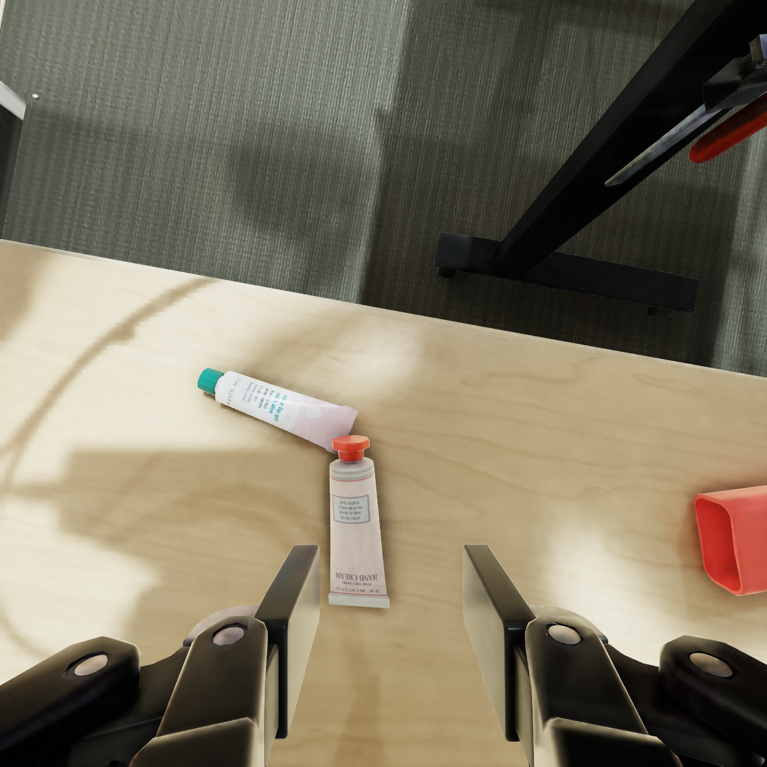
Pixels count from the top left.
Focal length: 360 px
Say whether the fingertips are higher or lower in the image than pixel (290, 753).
Higher
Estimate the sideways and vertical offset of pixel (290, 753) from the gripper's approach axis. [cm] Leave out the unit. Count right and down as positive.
(-4.7, 12.0)
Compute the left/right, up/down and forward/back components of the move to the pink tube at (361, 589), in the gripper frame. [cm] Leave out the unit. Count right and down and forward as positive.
(-1.3, 3.8, 6.6)
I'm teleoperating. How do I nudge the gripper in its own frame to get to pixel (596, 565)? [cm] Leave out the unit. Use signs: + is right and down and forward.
(10.1, 2.9, 7.2)
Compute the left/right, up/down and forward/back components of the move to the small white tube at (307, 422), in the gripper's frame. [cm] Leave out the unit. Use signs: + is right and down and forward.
(-3.8, -4.0, 6.3)
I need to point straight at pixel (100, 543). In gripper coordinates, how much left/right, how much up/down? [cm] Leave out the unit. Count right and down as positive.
(-14.0, 1.9)
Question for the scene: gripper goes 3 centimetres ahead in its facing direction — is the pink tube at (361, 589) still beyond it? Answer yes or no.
Yes
